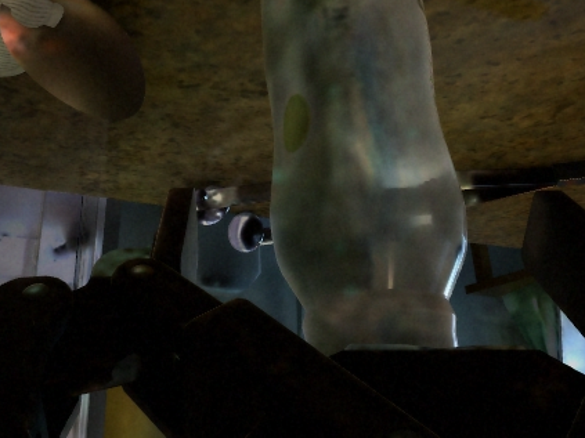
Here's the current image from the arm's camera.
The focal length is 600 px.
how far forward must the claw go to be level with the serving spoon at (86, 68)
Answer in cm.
16.5 centimetres
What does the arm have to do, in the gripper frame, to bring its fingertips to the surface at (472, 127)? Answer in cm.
right 13.6 centimetres, down 6.3 centimetres, forward 25.8 centimetres
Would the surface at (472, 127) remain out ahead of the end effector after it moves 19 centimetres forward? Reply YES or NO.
YES
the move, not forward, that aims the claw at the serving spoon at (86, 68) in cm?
left 11.5 centimetres, up 0.1 centimetres
